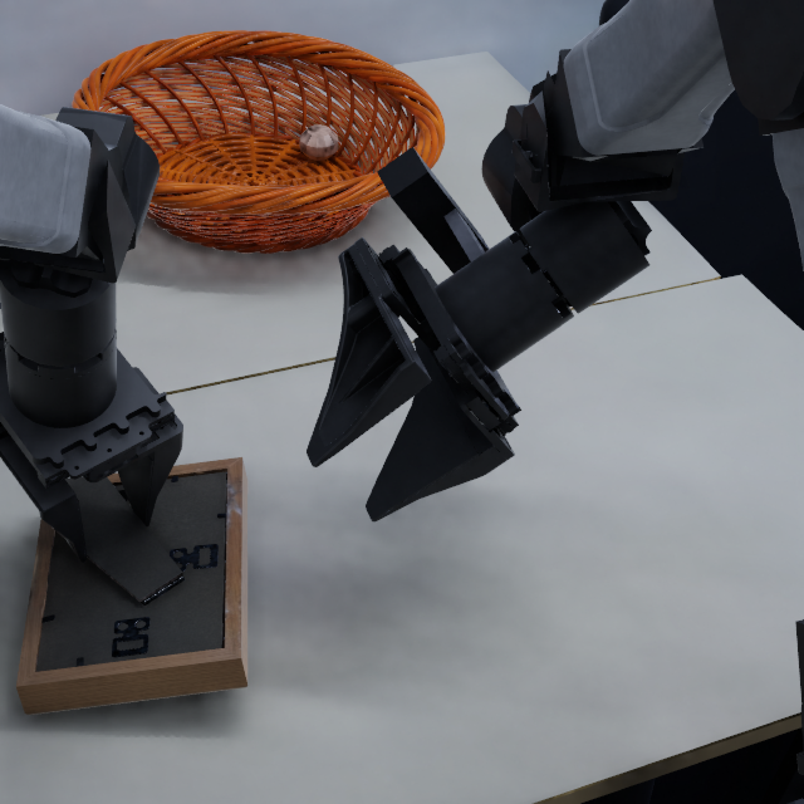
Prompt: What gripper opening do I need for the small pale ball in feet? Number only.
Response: 0.1

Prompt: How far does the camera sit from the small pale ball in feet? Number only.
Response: 4.6

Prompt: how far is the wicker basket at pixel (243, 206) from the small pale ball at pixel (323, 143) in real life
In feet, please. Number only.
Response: 0.6

